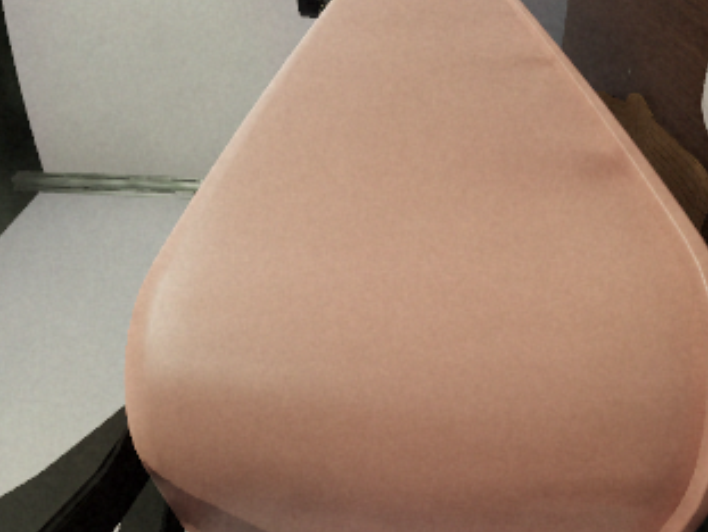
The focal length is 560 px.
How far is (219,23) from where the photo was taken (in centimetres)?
77.6

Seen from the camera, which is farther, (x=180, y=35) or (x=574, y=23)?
(x=180, y=35)

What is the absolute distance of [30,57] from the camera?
33.01 inches

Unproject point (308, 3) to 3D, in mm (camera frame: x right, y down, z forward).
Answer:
(-42, -214, 421)

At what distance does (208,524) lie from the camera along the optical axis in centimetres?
8.6

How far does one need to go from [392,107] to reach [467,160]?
1.19 inches

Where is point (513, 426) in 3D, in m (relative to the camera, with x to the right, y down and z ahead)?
(0.019, 0.020, 0.064)

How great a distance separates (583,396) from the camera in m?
0.063

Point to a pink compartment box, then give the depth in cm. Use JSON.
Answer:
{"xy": [442, 399], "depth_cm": 6.6}

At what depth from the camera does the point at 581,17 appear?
1.909 ft

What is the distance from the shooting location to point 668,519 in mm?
66

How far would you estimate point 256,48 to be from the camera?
798mm

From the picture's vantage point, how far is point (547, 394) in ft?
0.208

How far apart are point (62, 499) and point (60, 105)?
40.08 inches

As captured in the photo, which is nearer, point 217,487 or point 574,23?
point 217,487

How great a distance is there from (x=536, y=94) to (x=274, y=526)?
10.5cm

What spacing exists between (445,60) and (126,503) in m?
0.130
